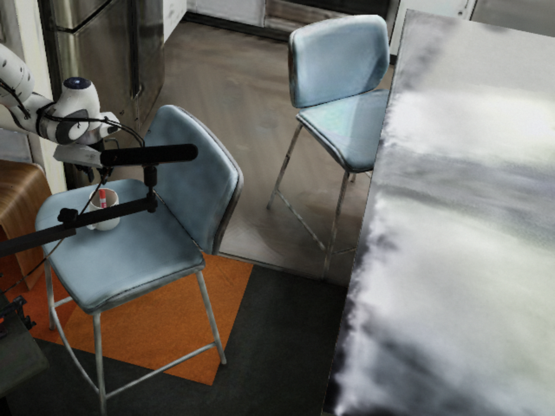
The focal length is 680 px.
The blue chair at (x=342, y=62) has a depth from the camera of 275 centimeters.
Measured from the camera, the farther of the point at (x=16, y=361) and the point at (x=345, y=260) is the point at (x=345, y=260).
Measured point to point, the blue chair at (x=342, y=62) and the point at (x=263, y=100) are 109 centimeters apart.
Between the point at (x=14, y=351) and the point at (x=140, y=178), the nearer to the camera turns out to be the point at (x=14, y=351).
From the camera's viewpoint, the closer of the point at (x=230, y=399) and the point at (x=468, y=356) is the point at (x=468, y=356).
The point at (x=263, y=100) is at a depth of 379 centimeters.
